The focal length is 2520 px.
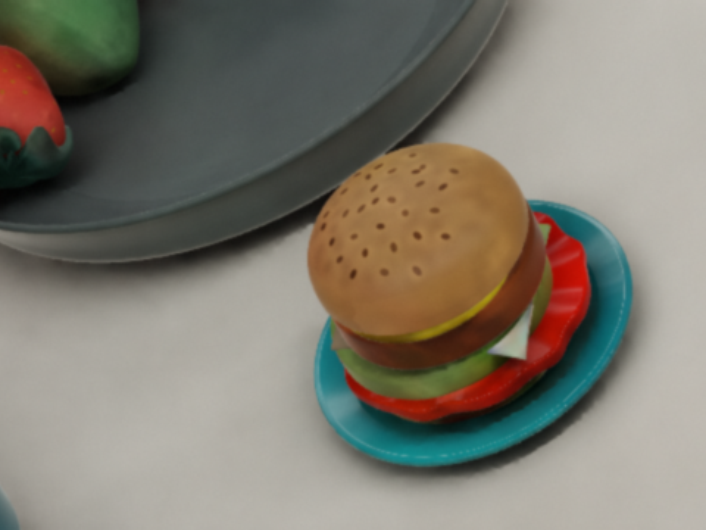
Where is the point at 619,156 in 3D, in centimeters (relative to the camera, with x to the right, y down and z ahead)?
(8.4, -3.4, 79.0)

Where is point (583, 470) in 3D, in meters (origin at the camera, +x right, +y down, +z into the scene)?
(0.065, 0.058, 0.710)

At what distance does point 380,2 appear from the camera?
2.883 ft

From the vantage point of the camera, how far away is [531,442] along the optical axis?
2.377 ft

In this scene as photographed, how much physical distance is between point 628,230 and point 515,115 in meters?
0.07

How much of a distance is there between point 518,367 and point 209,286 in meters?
0.15

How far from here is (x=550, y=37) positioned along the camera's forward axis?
84.2 cm

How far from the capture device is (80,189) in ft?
2.87

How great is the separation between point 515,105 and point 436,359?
14.2cm

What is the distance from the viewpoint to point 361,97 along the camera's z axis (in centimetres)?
84.7

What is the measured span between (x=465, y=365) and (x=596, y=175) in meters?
0.10

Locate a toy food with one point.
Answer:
(430, 357)

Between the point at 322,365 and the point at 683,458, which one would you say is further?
the point at 322,365

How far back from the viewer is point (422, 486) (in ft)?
2.39

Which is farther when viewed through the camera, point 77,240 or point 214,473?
point 77,240

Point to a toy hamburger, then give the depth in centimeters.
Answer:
(415,276), 69.7 centimeters

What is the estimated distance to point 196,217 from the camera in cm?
80.6

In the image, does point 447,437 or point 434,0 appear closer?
point 447,437

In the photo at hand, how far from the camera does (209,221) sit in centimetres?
81.1
